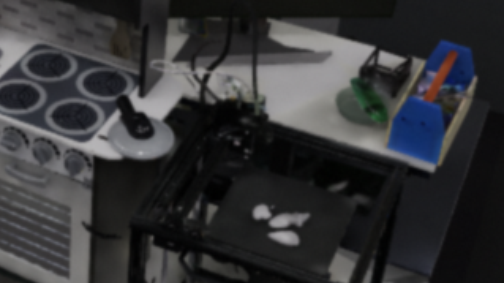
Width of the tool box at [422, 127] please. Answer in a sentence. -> From the image, the width of the tool box at [422, 127] is estimated at 0.12 m.
